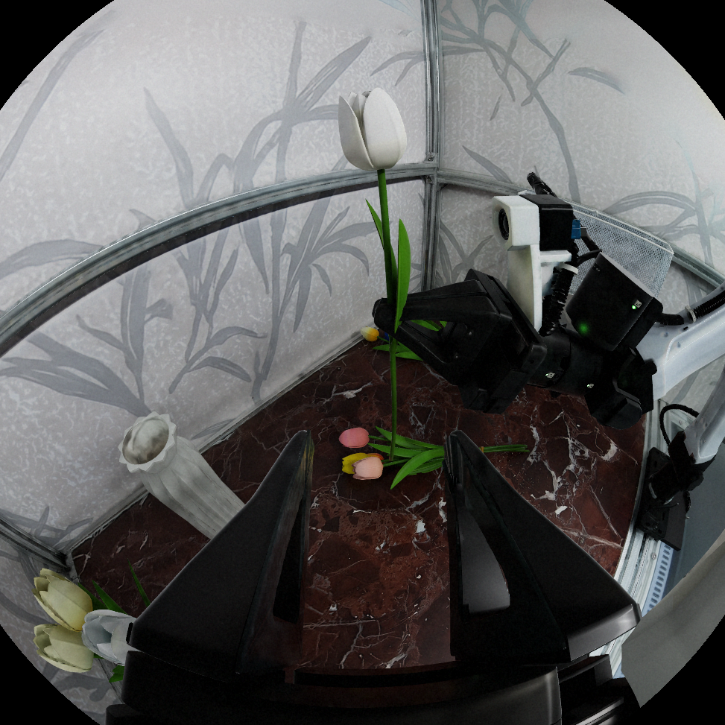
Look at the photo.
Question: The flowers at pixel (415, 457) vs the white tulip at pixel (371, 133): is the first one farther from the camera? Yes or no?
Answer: yes

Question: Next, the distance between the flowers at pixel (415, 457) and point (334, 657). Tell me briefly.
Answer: Straight line: 0.312 m.

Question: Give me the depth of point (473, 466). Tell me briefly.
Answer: That's 0.076 m.

